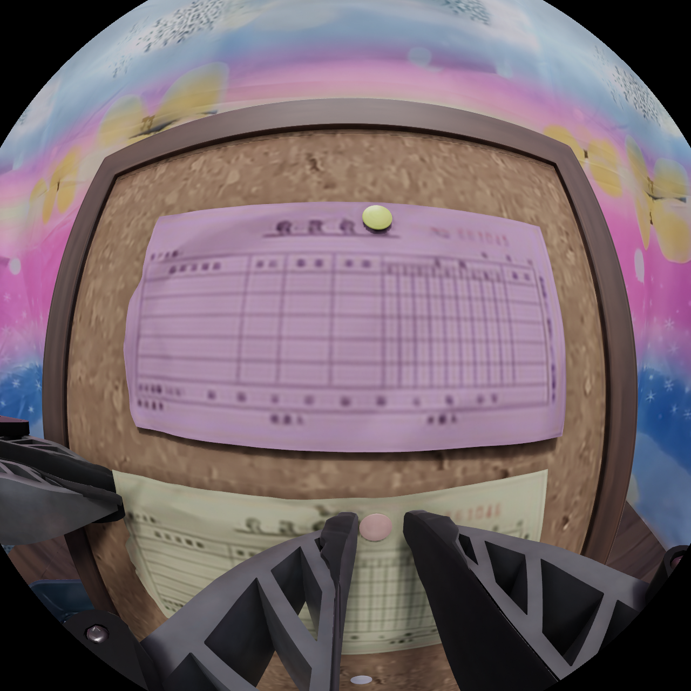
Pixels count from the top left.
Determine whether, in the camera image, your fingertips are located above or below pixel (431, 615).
above

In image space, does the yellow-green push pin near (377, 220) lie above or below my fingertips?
above

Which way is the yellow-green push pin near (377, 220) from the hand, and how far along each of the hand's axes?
right by 0.1 inches, up by 3.9 inches, forward by 0.5 inches

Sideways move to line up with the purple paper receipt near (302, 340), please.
left by 0.8 inches

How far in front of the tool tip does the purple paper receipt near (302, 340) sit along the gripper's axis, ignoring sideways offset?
about 0.5 inches

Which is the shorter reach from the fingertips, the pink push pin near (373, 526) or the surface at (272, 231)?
the pink push pin near (373, 526)

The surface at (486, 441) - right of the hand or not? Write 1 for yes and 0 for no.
1

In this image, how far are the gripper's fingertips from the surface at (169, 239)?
about 4.9 inches

